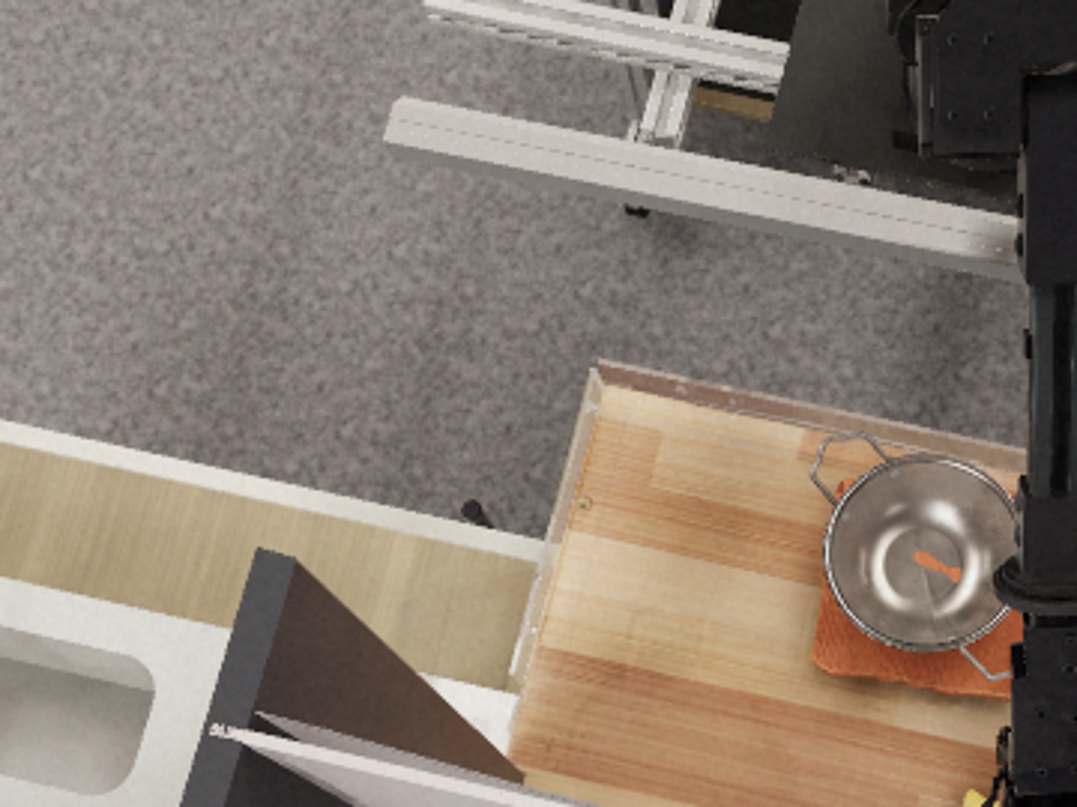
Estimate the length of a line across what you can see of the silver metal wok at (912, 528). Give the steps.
Real size ≈ 9.6 cm
Endpoints: (906, 651), (916, 454)
Size in the image = sqrt((916 - 906)^2 + (651 - 454)^2) = 197 px
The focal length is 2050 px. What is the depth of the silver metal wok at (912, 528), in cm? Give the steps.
Depth = focal length * real size / size in the image = 2050 * 9.6 / 197 = 99.9 cm
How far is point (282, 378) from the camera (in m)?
1.678
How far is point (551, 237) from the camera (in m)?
1.696
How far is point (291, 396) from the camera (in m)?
1.675
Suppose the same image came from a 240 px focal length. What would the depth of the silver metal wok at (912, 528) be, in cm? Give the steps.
Depth = focal length * real size / size in the image = 240 * 9.6 / 197 = 11.7 cm
